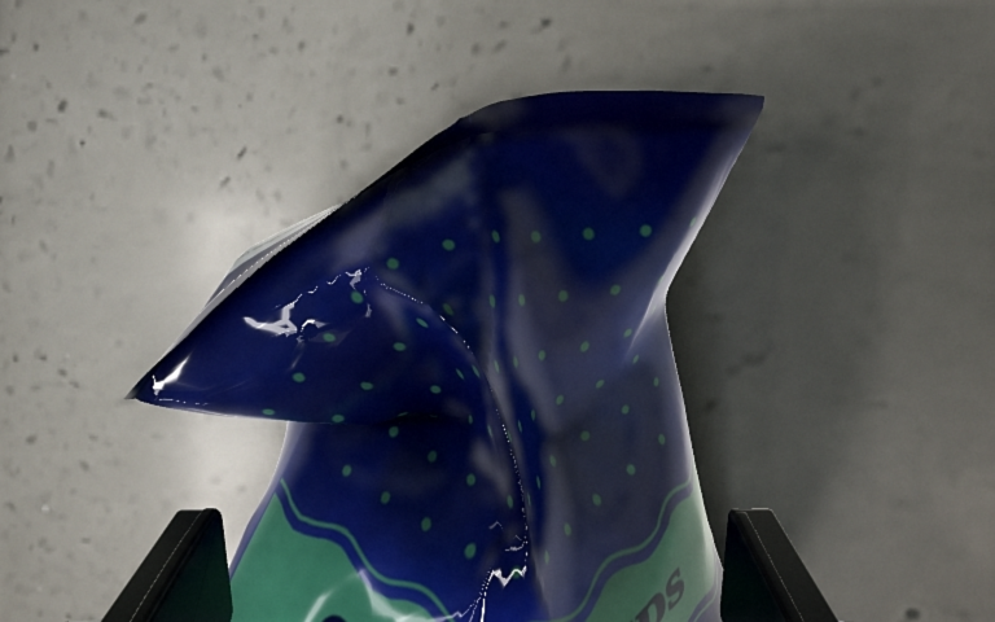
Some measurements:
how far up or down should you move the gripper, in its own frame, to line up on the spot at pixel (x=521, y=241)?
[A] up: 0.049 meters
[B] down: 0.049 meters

A

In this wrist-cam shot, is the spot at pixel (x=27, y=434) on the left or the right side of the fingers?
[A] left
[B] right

A

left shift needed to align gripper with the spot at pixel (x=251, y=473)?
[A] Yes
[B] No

A

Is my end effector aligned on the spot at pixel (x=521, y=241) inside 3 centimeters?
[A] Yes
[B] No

B

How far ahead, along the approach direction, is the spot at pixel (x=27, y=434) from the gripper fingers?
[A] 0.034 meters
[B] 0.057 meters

B

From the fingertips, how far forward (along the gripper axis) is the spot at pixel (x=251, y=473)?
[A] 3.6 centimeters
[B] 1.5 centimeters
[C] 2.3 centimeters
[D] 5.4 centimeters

D

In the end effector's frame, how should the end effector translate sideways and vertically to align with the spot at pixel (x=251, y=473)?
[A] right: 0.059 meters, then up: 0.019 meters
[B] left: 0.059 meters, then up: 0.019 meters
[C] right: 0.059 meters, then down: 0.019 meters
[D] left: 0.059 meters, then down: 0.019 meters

D

